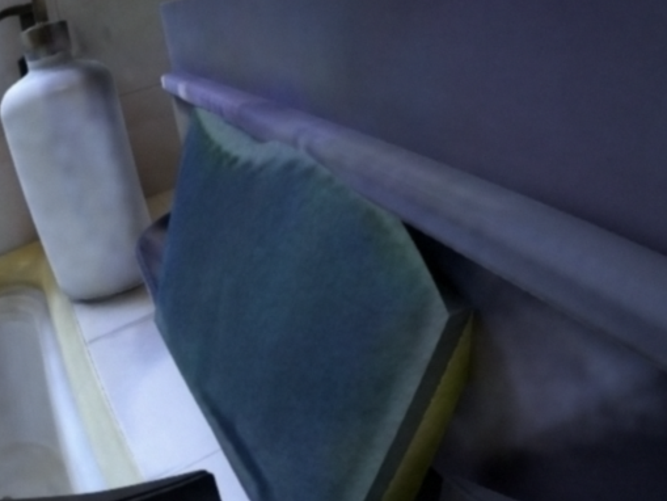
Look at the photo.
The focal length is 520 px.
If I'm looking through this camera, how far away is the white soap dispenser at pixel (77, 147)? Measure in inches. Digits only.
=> 9.9
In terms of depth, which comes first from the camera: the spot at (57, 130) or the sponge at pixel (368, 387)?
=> sponge at pixel (368, 387)
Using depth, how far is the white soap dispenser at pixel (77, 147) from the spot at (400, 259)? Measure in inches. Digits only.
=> 9.3
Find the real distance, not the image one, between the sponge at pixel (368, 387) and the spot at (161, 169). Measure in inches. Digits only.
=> 15.6
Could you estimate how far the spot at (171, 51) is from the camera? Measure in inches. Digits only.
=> 8.4
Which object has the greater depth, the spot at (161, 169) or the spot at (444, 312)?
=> spot at (161, 169)
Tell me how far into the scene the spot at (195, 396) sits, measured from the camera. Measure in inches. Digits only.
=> 5.6
